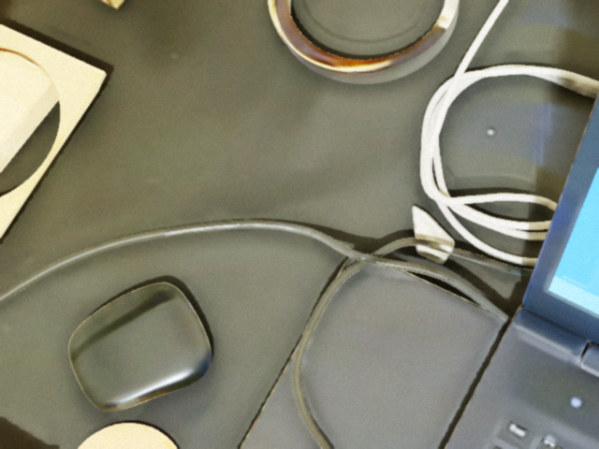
[request] Width across the black rounded case, please.
[reply] For the black rounded case, the width is 2.4 inches.
[request] Please determine how far apart the wooden plate at column 77, row 92 and the ring at column 379, row 75 are.
[reply] From the wooden plate at column 77, row 92 to the ring at column 379, row 75 it is 5.9 inches.
